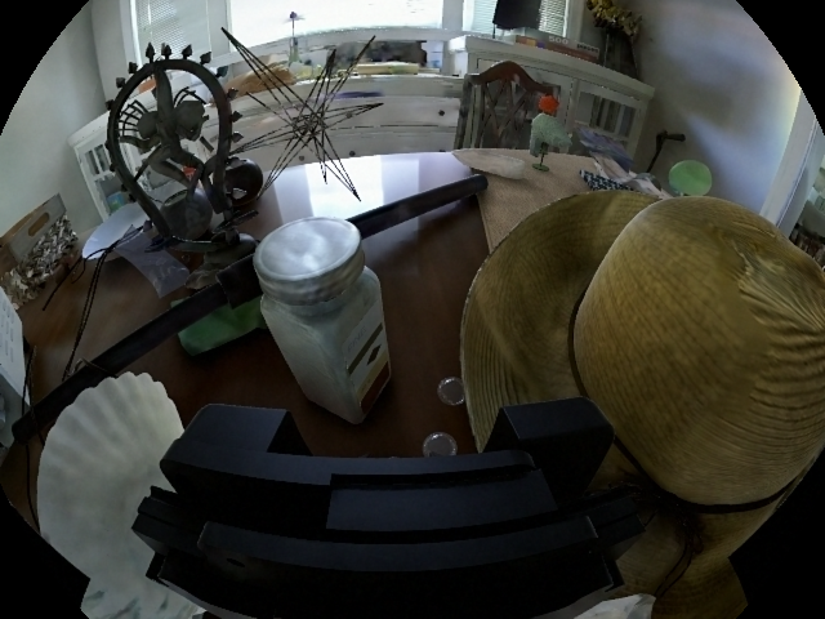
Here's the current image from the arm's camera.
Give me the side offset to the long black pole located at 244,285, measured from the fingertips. 4.3 inches left
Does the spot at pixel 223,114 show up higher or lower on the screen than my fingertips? higher
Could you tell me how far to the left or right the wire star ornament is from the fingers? 5.0 inches left
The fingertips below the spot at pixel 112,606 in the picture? no
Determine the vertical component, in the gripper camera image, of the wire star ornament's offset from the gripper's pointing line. 10.4 inches up
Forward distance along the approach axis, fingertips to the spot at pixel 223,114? ~4.3 inches
